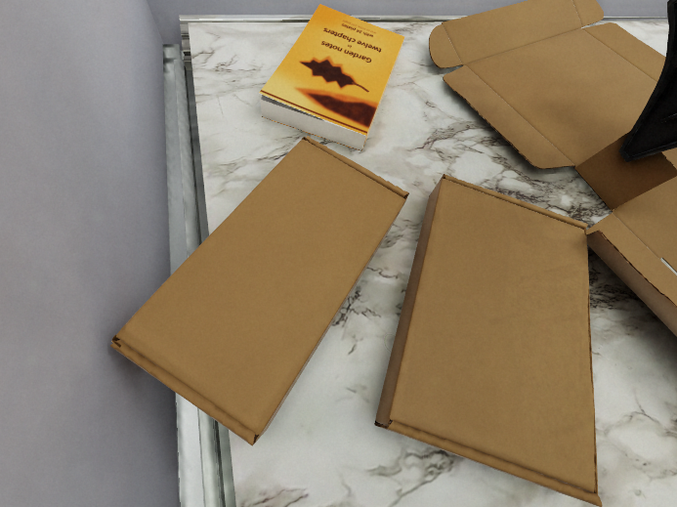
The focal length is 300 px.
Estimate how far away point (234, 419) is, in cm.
15.2
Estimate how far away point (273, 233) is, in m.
0.19
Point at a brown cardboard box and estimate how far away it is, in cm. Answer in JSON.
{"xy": [206, 337], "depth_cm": 16.4}
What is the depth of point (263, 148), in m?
0.29
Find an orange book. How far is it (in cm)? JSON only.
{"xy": [317, 71], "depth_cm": 31.1}
